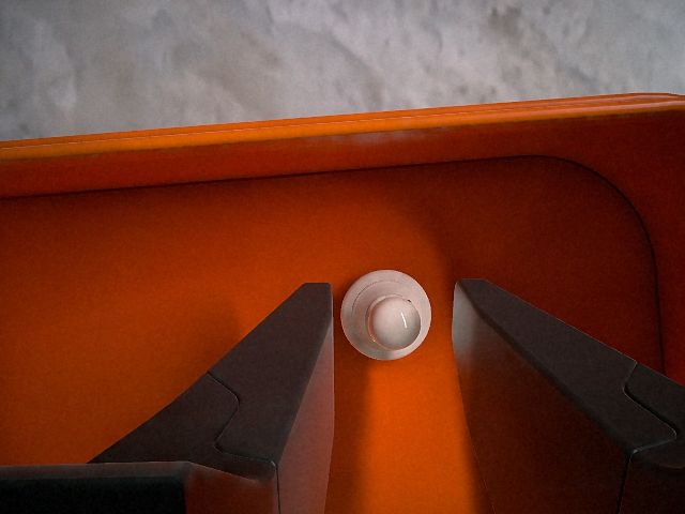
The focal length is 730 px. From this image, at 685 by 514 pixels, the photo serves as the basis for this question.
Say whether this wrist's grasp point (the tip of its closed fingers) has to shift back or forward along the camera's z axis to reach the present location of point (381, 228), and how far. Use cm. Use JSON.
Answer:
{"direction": "forward", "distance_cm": 2.4}

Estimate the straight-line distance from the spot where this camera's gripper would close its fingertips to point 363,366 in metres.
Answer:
0.027

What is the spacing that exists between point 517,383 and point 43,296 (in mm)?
90

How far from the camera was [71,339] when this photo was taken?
13.3 cm

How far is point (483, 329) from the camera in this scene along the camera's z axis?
9.0cm

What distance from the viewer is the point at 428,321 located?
12.9 cm

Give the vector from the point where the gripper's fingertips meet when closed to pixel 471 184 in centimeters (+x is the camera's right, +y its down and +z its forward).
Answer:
(1.6, -2.2, 2.5)

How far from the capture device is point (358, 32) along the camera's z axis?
13.8cm

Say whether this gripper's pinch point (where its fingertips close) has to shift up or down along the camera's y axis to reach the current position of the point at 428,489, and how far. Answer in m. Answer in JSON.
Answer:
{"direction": "down", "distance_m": 0.034}

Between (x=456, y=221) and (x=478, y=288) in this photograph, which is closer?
(x=478, y=288)

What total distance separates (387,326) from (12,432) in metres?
0.074

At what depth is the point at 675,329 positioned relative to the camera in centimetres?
12.9

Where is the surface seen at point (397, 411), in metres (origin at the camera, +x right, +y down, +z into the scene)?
(0.010, 0.028, 0.134)

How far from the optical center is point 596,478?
0.063 m

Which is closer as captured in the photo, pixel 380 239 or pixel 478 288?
pixel 478 288

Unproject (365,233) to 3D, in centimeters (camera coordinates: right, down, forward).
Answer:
(0.4, -0.4, 13.4)

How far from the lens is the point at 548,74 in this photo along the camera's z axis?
13.9 cm

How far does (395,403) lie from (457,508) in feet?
0.073

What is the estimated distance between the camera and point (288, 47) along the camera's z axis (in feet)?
0.452

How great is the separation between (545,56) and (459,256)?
0.137ft

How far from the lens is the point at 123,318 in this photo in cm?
13.3

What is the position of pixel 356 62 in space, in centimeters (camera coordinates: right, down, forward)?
(0.3, -3.7, 13.8)

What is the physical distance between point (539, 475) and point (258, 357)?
3.2cm

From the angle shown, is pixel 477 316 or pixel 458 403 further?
pixel 458 403

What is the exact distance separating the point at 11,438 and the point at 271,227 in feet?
0.198
